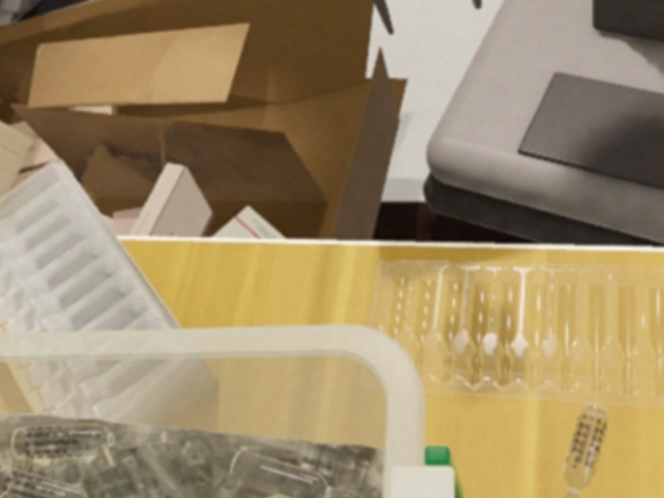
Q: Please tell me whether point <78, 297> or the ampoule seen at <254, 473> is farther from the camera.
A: point <78, 297>
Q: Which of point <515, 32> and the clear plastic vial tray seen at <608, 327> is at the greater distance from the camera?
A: point <515, 32>
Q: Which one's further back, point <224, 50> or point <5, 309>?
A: point <224, 50>
